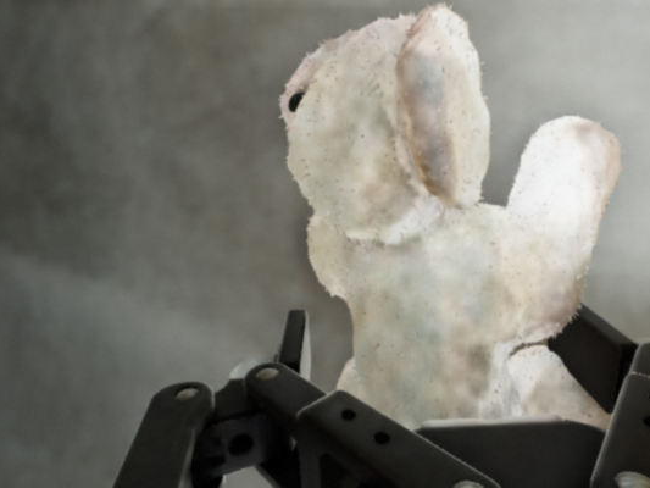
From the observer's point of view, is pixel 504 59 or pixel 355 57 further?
pixel 504 59

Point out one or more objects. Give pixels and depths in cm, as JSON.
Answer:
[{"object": "white plush toy", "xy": [382, 188], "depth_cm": 10.5}]

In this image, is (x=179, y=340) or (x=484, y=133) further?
(x=179, y=340)

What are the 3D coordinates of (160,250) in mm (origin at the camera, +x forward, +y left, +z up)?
(213, 78, -3)

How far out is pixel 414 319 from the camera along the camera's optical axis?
0.121 m

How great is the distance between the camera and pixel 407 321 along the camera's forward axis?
0.123 meters

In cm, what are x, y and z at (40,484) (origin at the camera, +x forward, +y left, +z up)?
(26.6, 16.7, -14.2)

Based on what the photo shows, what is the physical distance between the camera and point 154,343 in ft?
0.749

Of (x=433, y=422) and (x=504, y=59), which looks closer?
(x=433, y=422)

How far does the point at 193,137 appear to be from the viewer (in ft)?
0.641

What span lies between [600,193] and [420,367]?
81 mm

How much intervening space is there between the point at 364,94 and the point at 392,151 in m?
0.015

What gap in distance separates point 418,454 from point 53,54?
213mm

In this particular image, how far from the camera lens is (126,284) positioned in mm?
221

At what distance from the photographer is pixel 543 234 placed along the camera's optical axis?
0.127 meters

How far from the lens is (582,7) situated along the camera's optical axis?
0.161 metres

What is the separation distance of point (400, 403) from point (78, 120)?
0.182 metres

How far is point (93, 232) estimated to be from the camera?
0.705 ft
